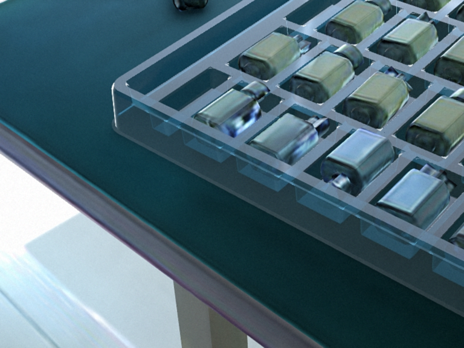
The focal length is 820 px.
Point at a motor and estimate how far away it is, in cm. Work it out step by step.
Position in the image: (360, 104)
Edge pixels: (363, 83), (394, 115)
Size in the image = √((394 − 363)² + (115 − 83)²) = 45 px
Physical size ≈ 2.0 cm
Depth = focal length × physical size ÷ size in the image = 820 × 2.0 ÷ 45 = 36.4 cm
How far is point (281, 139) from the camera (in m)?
0.34
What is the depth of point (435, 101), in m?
0.35
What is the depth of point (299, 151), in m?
0.34
